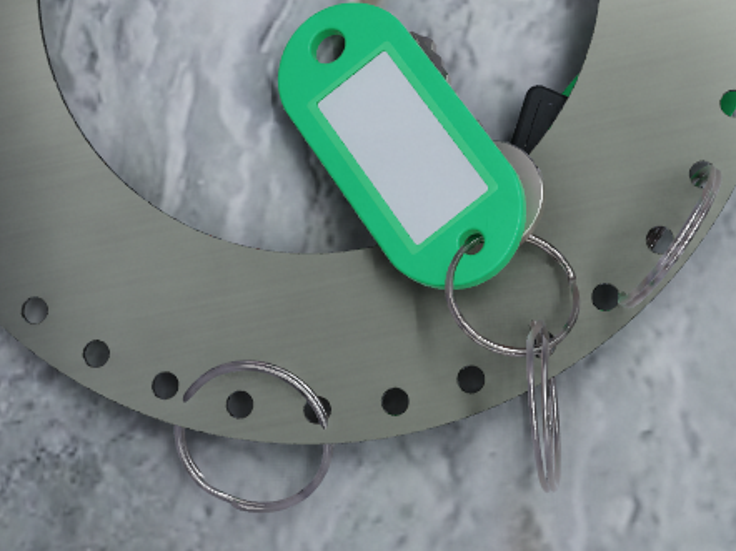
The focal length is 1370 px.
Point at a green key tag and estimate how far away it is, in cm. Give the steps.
Pixel: (385, 119)
Endpoints: (371, 233), (487, 135)
Size in pixels = sqrt((487 - 371)^2 + (233 - 135)^2) = 152 px
Physical size ≈ 2.2 cm
Depth = focal length * physical size / size in pixels = 1370 * 2.2 / 152 = 19.8 cm
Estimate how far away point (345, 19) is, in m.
0.207
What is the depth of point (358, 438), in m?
0.197
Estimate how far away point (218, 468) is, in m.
0.205
